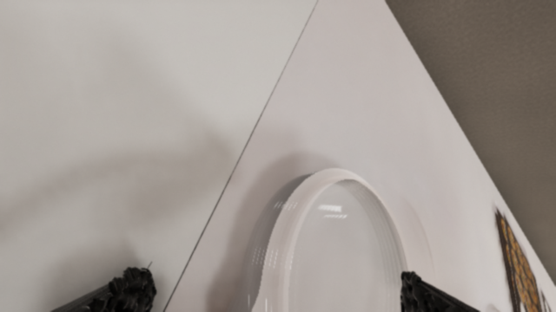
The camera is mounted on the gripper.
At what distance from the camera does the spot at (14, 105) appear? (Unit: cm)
8.8 cm.
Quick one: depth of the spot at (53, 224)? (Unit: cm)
8.7 cm, roughly.
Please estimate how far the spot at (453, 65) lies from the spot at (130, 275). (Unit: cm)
58.2 cm
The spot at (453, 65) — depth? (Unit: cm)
Roughly 46.3 cm from the viewpoint.
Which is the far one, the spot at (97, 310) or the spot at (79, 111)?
The spot at (79, 111) lies farther out.
